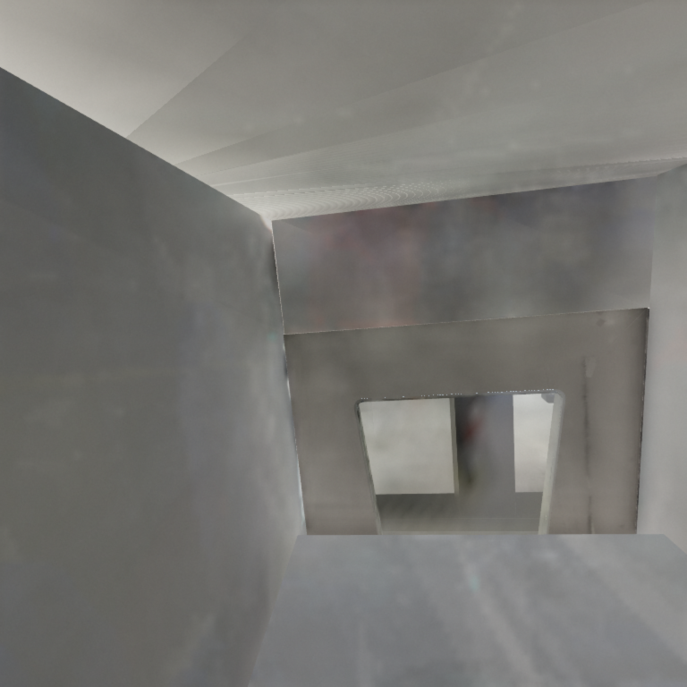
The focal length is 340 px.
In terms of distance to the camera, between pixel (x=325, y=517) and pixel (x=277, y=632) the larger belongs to pixel (x=325, y=517).
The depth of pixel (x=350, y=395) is 257 millimeters.
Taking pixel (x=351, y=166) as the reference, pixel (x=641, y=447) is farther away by 91 millimeters.
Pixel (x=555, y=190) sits 218 millimeters from the camera.
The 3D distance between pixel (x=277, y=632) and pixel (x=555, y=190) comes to 303 millimeters.
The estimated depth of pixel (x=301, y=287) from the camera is 246 millimeters.
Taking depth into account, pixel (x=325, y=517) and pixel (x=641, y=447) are 234 millimeters apart.
